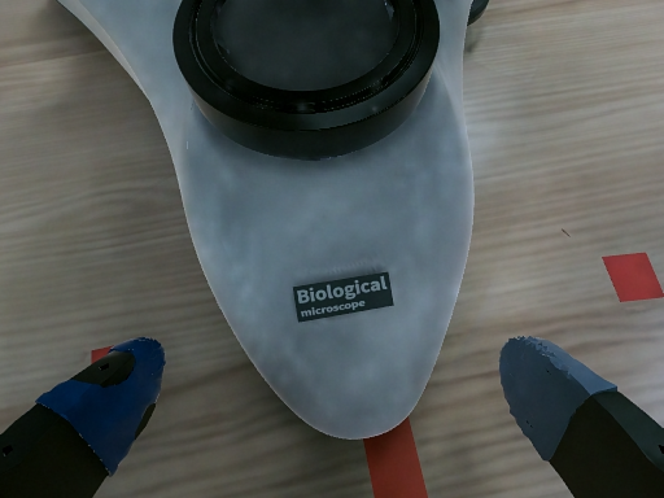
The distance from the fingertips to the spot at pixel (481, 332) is 7.0 cm.
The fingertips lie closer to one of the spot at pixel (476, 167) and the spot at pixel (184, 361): the spot at pixel (184, 361).
